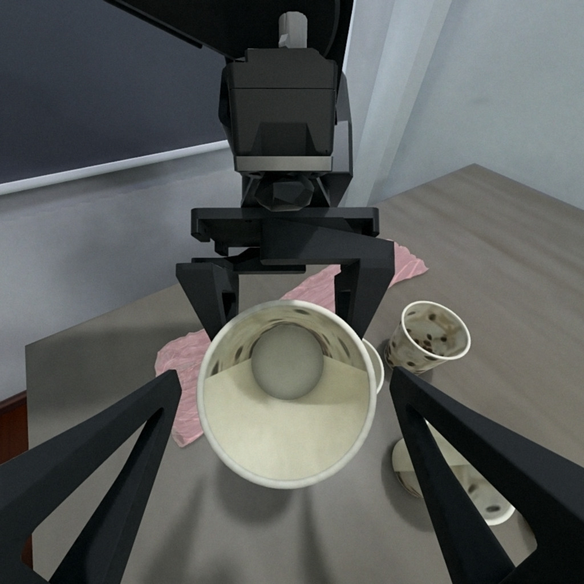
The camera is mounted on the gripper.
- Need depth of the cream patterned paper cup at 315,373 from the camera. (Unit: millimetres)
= 187
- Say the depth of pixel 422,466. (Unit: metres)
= 0.08
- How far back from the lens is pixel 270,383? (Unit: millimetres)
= 185
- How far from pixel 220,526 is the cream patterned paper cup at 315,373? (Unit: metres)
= 0.19
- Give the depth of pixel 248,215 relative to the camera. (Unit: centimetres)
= 12
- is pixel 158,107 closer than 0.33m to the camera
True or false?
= false
